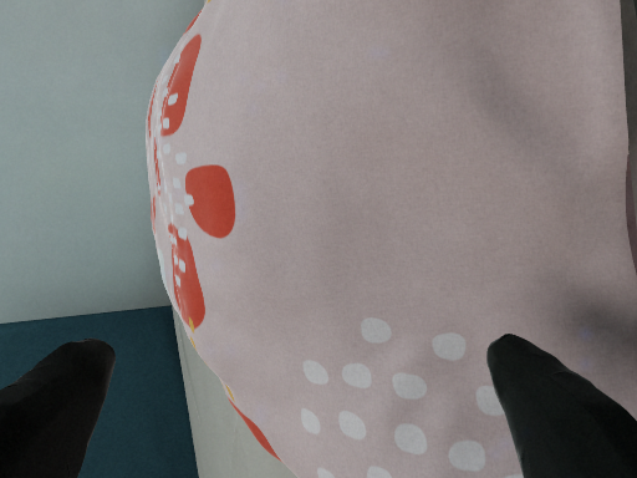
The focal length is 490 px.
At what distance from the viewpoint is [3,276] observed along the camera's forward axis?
125.1 cm

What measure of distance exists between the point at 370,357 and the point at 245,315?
6.9 cm

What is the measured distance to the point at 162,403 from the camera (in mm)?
1272

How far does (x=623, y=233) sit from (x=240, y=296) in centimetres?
17.1

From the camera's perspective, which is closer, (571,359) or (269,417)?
(571,359)

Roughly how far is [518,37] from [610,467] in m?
0.14

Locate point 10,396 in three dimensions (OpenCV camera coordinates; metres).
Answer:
(-0.048, 0.024, 0.079)

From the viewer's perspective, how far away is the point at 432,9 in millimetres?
168

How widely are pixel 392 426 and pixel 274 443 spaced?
0.09m

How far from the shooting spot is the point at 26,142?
1.04m

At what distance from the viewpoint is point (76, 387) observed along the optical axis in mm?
90

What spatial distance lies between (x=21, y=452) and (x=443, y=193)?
0.529 feet

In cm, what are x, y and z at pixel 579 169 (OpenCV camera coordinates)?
(9.4, -2.7, 17.6)

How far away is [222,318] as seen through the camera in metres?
0.28

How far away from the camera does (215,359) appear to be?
0.973ft

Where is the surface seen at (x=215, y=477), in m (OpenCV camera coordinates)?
(-0.195, 0.436, 0.978)

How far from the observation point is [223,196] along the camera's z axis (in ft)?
0.80

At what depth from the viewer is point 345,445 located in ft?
0.77

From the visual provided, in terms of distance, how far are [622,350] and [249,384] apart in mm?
181
